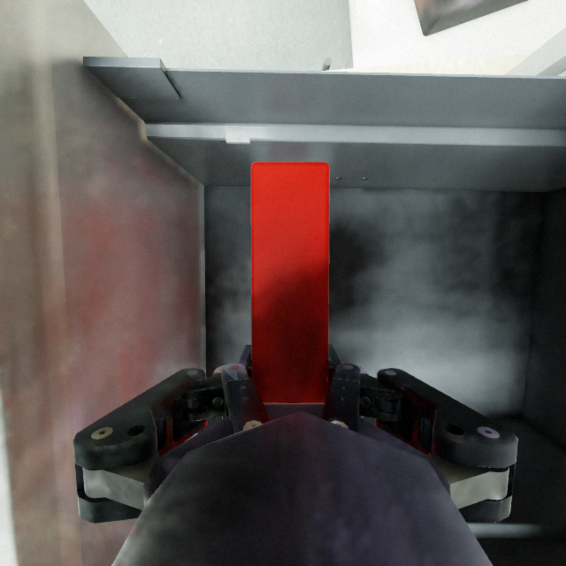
Operator: What's the range from the camera to the spot at column 525, row 430?
Robot: About 38.0 centimeters
Operator: Looking at this photo, would you say the spot at column 167, row 231 is nearer to the camera than the spot at column 546, row 403?
Robot: Yes
Operator: The spot at column 422, row 277 and the spot at column 167, row 231: distance?
Robot: About 30.6 centimeters
Operator: What distance is the spot at column 51, row 448 from the camera at?
Robot: About 13.0 centimeters
Operator: Can you tell me which is farther away, the spot at column 343, row 370 or the spot at column 125, row 187?
Robot: The spot at column 125, row 187
Operator: What's the depth to the spot at column 422, row 277?
Robot: About 38.5 centimeters
